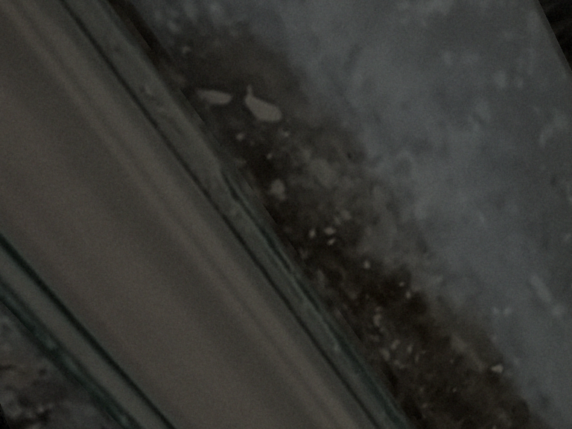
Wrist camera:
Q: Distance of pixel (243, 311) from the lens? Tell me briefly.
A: Depth: 302 millimetres.
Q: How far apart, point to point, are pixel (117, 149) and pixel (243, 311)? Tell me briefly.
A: Around 99 millimetres.
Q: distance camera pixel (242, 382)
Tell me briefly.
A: It's roughly 298 millimetres from the lens.
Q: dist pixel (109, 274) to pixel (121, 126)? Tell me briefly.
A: Just about 66 millimetres.
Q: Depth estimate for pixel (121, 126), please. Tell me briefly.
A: It's 272 millimetres away.
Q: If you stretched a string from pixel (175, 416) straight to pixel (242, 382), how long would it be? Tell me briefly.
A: Around 37 millimetres.
